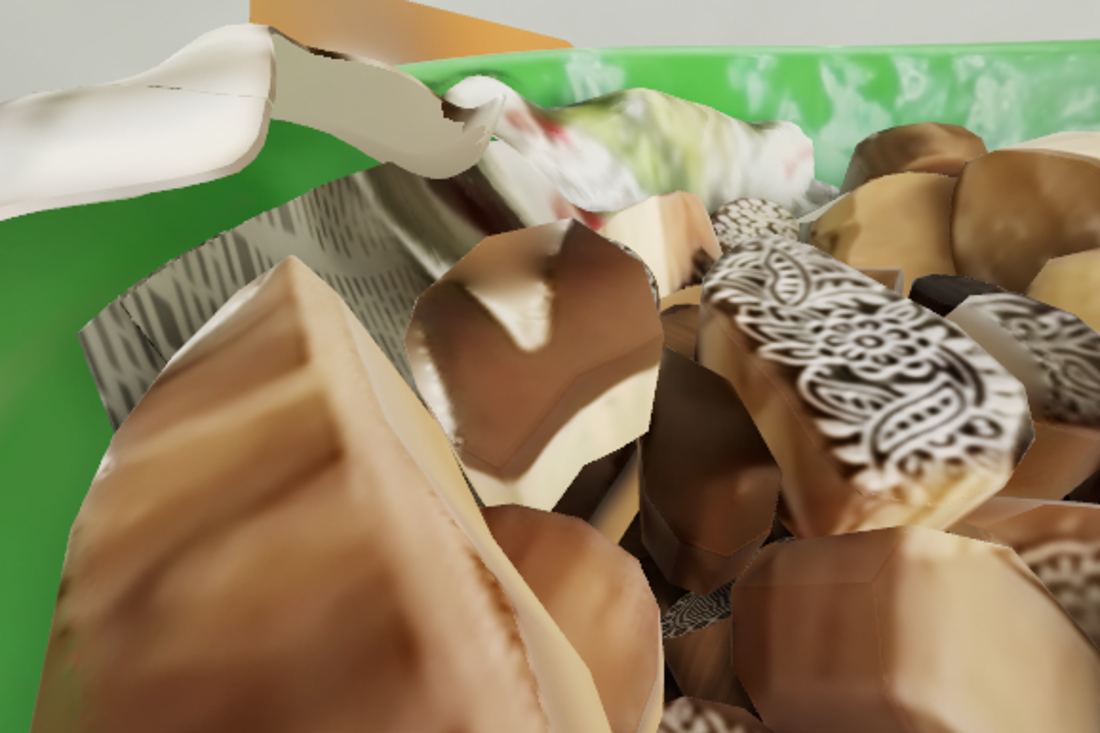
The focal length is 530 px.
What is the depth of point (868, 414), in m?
0.090
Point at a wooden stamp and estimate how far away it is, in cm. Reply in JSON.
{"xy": [535, 396], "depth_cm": 7.3}
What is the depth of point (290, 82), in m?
0.091
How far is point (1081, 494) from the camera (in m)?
0.110
